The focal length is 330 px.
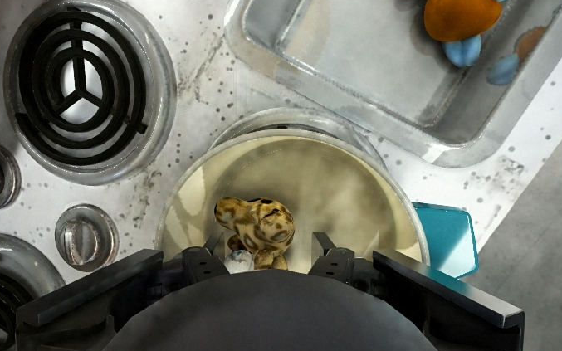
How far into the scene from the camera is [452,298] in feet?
0.337

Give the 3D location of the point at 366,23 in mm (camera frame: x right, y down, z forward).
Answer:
(68, -121, 268)

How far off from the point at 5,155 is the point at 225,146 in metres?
0.217

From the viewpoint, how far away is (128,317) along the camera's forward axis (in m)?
0.115

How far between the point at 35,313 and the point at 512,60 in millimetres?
260

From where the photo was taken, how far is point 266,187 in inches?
7.96

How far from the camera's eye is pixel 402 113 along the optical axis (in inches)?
10.71

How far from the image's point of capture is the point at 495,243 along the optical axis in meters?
0.746

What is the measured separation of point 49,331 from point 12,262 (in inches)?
9.25

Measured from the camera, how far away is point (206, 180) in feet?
0.588

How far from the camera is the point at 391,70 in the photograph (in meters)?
0.269

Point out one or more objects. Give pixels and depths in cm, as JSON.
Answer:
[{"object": "blue orange plush toy", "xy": [462, 6], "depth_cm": 21.8}, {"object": "hob knob", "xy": [80, 245], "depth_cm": 23.8}]

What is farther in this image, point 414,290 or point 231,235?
point 231,235

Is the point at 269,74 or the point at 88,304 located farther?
the point at 269,74

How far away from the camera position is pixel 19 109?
23.9 centimetres

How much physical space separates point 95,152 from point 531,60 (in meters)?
0.281

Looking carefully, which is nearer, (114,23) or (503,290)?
(114,23)

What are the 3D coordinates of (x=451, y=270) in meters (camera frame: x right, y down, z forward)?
(0.069, 0.039, 0.138)
